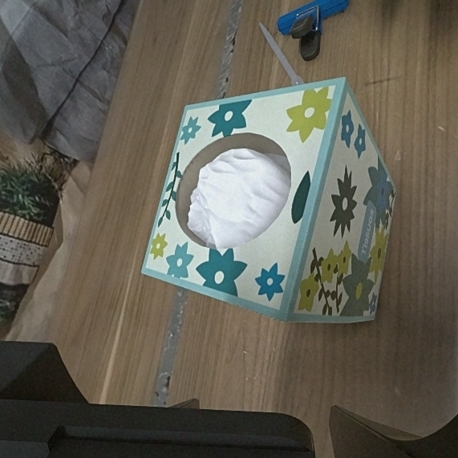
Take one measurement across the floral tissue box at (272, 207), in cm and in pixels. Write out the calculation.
Physical size ≈ 11.1 cm
Edges: (255, 311), (294, 85)
Size in pixels = √((294 − 255)² + (311 − 85)²) = 229 px
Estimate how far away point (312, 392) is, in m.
0.247
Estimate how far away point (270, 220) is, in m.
0.153
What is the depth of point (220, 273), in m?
0.157
